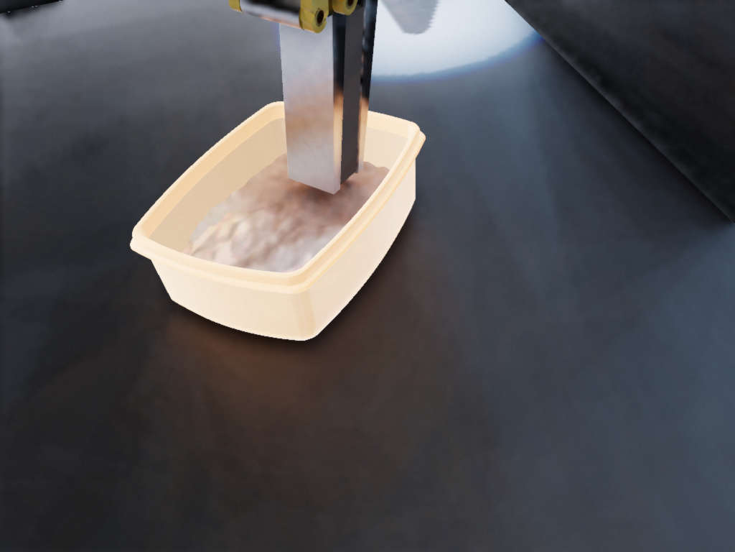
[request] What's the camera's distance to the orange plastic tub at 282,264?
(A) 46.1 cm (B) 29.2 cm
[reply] (B)
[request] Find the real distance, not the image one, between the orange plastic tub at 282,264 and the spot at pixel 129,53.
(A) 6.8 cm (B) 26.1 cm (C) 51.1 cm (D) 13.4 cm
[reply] (B)
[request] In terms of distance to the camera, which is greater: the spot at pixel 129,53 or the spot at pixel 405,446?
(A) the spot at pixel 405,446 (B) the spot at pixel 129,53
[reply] (B)
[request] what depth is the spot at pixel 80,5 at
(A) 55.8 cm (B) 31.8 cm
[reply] (A)
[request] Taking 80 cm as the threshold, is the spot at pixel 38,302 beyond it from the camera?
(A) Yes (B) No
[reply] (B)
